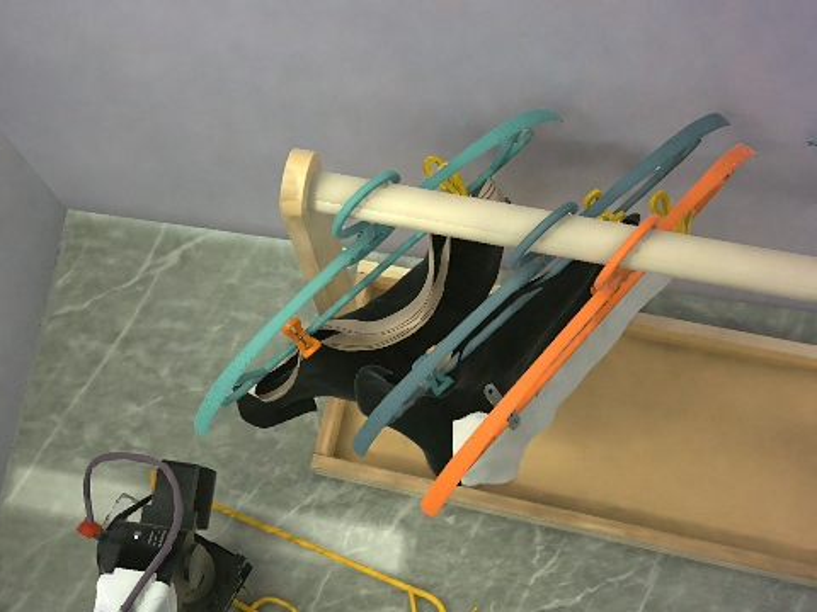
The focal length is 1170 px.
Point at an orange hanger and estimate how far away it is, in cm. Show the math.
Position in the image: (611, 289)
Opposite edges: (423, 497), (738, 144)
Span in the image = √((738 - 423)² + (497 - 144)²) = 473 px
Real span ≈ 34.8 cm
Distance from the camera = focal length · real span / span in the image = 1170 · 34.8 / 473 = 86.1 cm
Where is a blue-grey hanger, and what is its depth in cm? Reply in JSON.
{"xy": [363, 439], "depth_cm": 89.5}
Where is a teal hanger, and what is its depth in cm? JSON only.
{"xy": [228, 378], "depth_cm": 86.7}
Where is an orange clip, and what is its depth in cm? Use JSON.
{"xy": [295, 337], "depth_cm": 91.0}
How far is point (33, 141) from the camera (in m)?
1.246
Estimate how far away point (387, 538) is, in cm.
126.5
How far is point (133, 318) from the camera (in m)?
1.377
